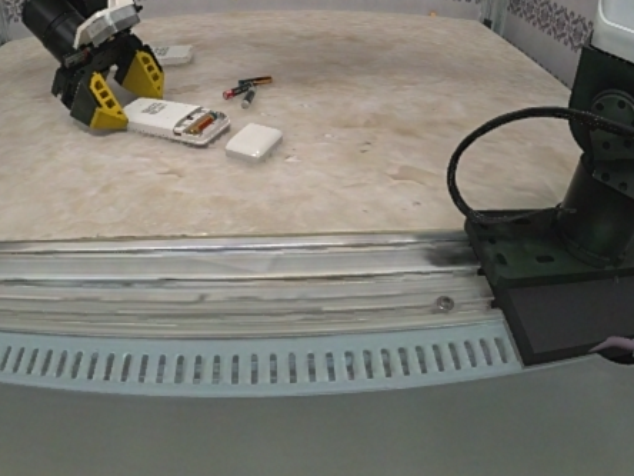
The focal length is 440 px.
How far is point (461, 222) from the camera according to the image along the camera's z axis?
0.344 m

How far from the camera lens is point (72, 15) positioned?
1.296 ft

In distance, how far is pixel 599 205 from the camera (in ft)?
0.828

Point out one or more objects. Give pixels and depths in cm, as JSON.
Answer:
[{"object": "white remote control", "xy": [149, 120], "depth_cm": 41.5}]

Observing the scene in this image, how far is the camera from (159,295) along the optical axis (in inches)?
10.81

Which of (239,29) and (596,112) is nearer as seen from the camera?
(596,112)

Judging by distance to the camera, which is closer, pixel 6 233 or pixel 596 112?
pixel 596 112

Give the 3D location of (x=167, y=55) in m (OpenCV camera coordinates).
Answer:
(-0.211, -0.264, 0.568)

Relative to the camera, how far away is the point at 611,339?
0.237 meters

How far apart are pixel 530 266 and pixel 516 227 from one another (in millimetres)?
40

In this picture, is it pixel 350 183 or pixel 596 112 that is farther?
pixel 350 183

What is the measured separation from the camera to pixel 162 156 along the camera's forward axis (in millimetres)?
397

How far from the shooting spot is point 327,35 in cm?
70.1

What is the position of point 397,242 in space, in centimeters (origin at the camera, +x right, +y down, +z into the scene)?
(6.0, 0.3, 32.5)

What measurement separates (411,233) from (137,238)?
8.23 inches

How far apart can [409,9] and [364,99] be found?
0.553m

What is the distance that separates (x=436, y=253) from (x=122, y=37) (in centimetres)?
39.7

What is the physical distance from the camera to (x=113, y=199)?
34.6 cm
